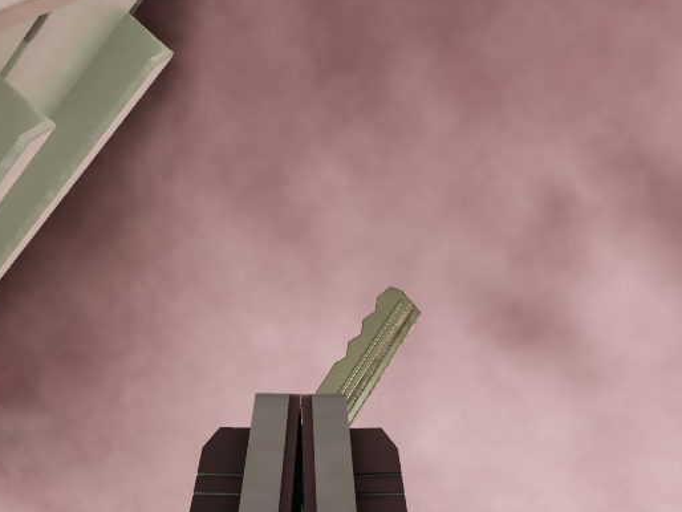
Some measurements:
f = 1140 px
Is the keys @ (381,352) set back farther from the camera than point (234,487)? yep
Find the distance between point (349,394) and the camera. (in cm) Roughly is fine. 21 centimeters
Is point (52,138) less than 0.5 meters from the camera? yep
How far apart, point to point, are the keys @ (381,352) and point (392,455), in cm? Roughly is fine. 5 centimeters
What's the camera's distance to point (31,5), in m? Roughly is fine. 0.19 meters
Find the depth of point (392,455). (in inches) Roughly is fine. 6 inches
